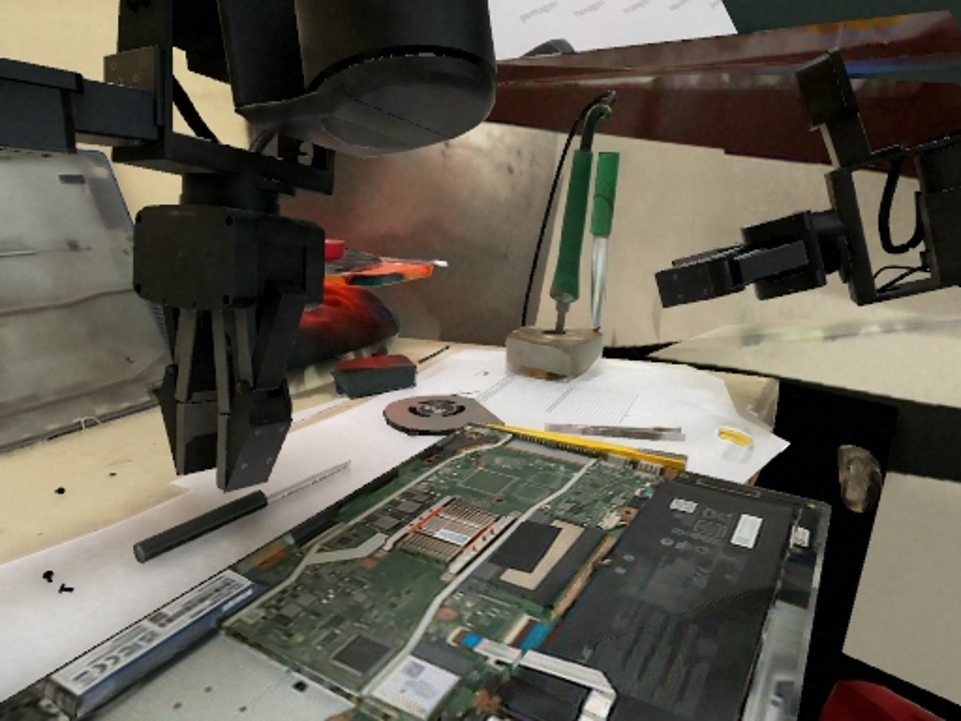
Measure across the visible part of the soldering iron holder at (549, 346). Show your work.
Real span ≈ 9.7 cm
Edge pixels: (506, 354), (602, 354)
Apparent span = 602 − 506 = 96 px
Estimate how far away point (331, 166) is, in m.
0.352
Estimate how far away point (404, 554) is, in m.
0.289
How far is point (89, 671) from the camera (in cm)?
21.7
